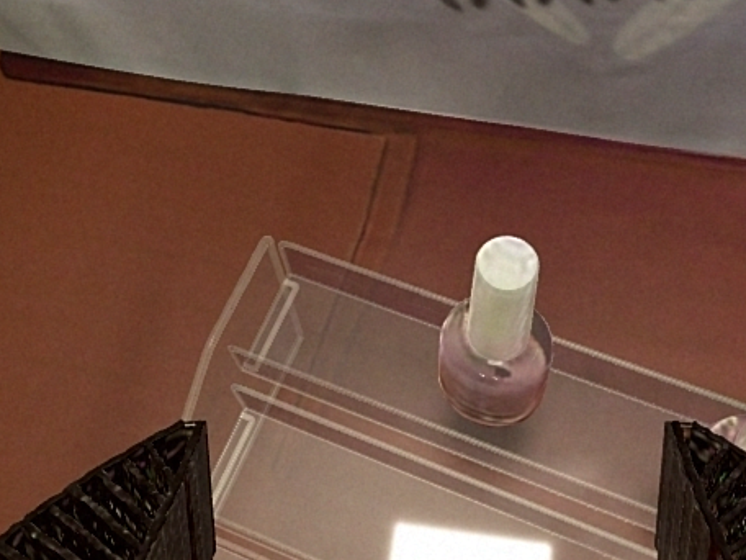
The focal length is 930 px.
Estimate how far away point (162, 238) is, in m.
0.386
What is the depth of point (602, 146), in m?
0.405
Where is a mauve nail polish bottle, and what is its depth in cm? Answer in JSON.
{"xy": [481, 405], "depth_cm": 26.8}
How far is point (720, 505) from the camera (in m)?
0.127
